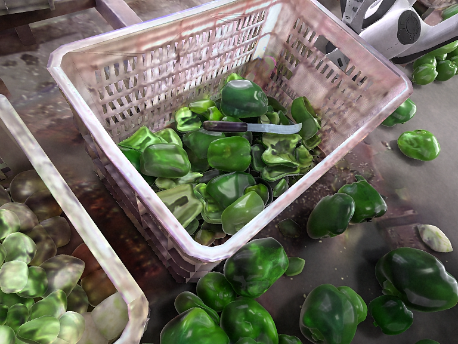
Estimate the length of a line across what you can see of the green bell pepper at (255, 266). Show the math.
Real span ≈ 11.6 cm
Opposite edges: (232, 286), (281, 245)
Span in pixels = sqrt((281 - 232)^2 + (286 - 245)^2) = 64 px
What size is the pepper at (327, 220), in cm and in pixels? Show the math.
Real span ≈ 11.1 cm
Opposite edges: (320, 238), (341, 192)
Span in pixels = sqrt((341 - 320)^2 + (238 - 192)^2) = 51 px
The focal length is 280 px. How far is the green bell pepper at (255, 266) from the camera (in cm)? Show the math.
Distance = focal length * real span / span in pixels = 280 * 11.6 / 64 = 50.8 cm
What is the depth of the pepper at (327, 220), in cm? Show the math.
Distance = focal length * real span / span in pixels = 280 * 11.1 / 51 = 60.9 cm
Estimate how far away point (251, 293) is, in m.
0.482
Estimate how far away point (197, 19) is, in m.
0.485
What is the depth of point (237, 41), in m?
0.622
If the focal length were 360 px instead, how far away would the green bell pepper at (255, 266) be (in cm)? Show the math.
Distance = focal length * real span / span in pixels = 360 * 11.6 / 64 = 65.2 cm
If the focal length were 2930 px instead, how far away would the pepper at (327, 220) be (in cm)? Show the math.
Distance = focal length * real span / span in pixels = 2930 * 11.1 / 51 = 637.7 cm
